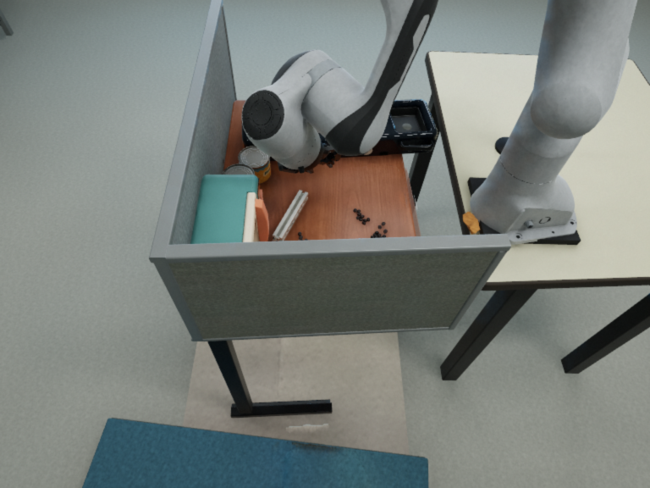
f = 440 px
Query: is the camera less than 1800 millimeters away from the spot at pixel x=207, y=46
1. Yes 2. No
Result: 1. Yes
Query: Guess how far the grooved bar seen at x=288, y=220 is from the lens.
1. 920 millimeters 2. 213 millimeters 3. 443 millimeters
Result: 1. 920 millimeters
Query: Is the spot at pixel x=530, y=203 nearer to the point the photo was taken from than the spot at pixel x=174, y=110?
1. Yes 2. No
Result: 1. Yes
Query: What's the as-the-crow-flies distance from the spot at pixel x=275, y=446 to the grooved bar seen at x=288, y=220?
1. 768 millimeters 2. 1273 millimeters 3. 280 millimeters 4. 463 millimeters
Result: 1. 768 millimeters
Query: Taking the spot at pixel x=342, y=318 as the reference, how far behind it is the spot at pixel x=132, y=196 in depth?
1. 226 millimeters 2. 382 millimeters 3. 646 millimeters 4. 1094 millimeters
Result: 4. 1094 millimeters
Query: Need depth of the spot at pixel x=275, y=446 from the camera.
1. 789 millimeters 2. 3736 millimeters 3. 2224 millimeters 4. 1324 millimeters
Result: 4. 1324 millimeters
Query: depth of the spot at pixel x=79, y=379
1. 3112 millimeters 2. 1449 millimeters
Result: 2. 1449 millimeters
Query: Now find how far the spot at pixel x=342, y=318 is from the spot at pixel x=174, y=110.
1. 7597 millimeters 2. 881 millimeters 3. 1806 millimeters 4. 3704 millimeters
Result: 3. 1806 millimeters
